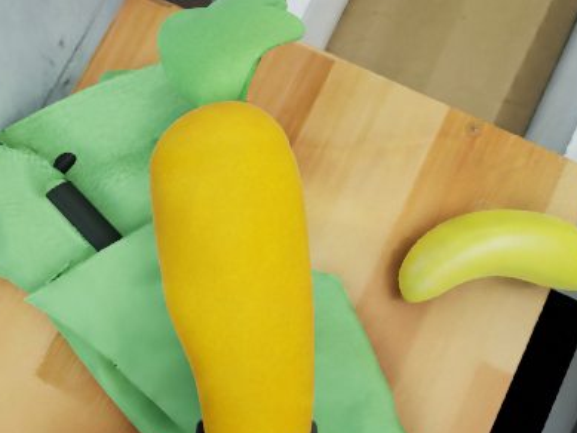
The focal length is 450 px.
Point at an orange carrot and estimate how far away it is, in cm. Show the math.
Position in the image: (209, 272)
Edge pixels: (162, 274), (311, 270)
Size in pixels = √((311 − 162)² + (274 − 270)²) = 149 px
Actual size ≈ 3.5 cm
Depth = focal length × actual size ÷ size in pixels = 450 × 3.5 ÷ 149 = 10.6 cm
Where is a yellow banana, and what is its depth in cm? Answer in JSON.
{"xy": [494, 238], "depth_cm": 17.6}
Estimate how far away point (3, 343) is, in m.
0.208
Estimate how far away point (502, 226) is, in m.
0.177
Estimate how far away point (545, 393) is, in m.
0.653
